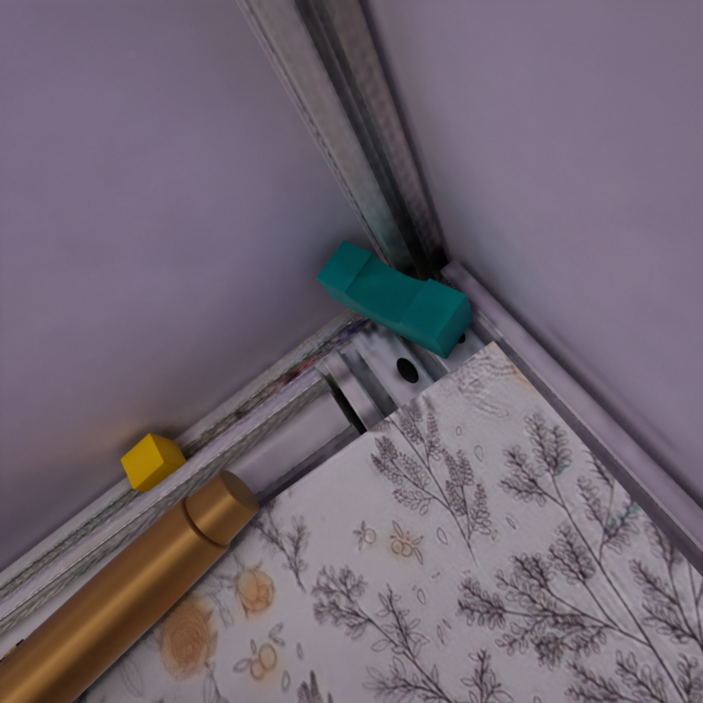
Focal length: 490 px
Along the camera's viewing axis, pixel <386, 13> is 15 cm out.
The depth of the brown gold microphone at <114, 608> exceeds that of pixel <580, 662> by 3 cm.
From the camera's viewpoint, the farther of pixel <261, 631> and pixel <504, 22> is pixel <261, 631>.
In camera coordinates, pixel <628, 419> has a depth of 20 cm.
